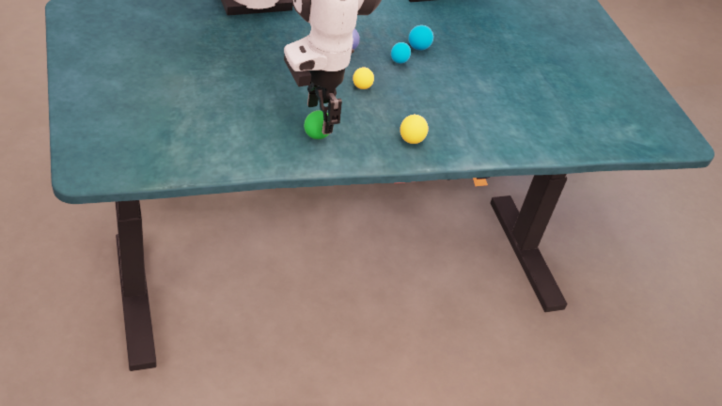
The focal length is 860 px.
Tell me how far into the scene the large yellow ball near (415, 132) sits, measured from the camera. A rough figure will do.
1.9 m

Please identify which of the surface at (128, 49) and the surface at (684, 377) is nearest the camera.
the surface at (128, 49)

The surface at (604, 57) — depth? A rough figure will do.
2.3 m

Relative to the camera, is the surface at (369, 5) nearer than the surface at (615, 107)? Yes or no?
yes

What is the depth value of the surface at (429, 313)? A rough figure will do.
2.5 m

I need the actual distance from the large yellow ball near (415, 132) to the surface at (684, 377), not the on-screen one. A rough figure will do.
1.2 m

camera to the surface at (504, 195) distance pls
A rough figure will do.
2.9 m

Estimate, in the real 3D scene, the distance from the surface at (369, 5) to the surface at (604, 57). A rough figure will do.
0.8 m

